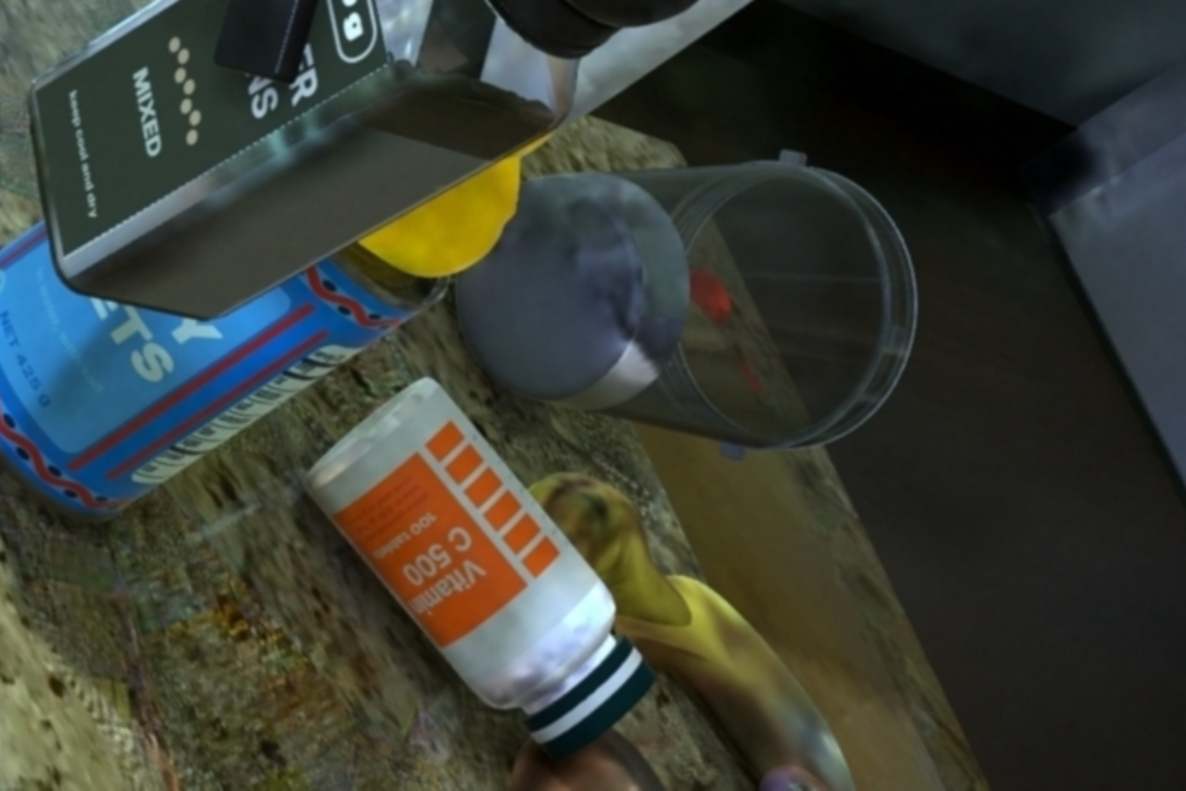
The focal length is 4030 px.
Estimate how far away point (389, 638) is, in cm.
115.2
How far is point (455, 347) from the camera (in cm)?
129.7
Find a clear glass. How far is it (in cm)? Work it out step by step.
Position in the image: (716, 297)
Edge pixels: (672, 168), (701, 436)
Size in pixels = √((701 - 672)² + (436 - 168)²) = 270 px
Real size ≈ 9.4 cm
Distance = focal length × real size / size in pixels = 4030 × 9.4 / 270 = 140.3 cm
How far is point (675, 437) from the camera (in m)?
1.634
